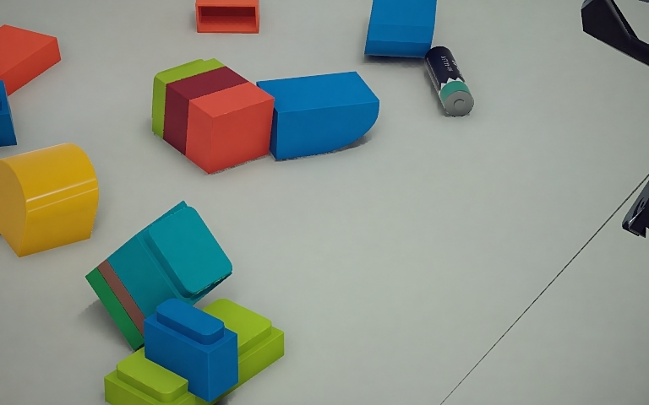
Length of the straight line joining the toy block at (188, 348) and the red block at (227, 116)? 16.6 centimeters
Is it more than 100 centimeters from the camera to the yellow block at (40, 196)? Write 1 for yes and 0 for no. 0
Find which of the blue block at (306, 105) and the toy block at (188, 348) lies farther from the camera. The blue block
